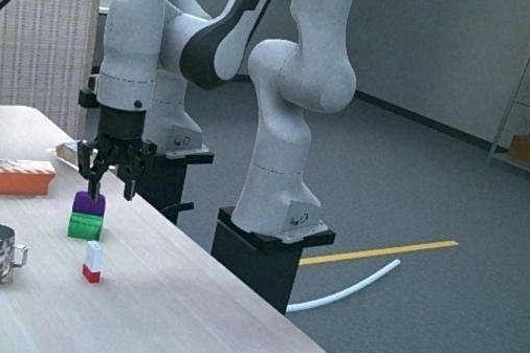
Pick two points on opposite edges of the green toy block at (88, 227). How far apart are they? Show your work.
Physical span ≈ 6.2 cm
Edges: (69, 224), (101, 229)
Span in pixels = √((101 − 69)² + (229 − 224)²) = 32 px
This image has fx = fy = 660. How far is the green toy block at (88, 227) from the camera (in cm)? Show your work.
Depth = focal length × physical span ÷ span in pixels = 660 × 6.2 ÷ 32 = 127.9 cm
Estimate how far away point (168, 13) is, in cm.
101.5
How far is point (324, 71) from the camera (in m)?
1.21
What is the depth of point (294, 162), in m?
1.34
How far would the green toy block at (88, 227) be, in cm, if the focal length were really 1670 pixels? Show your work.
Depth = focal length × physical span ÷ span in pixels = 1670 × 6.2 ÷ 32 = 323.6 cm
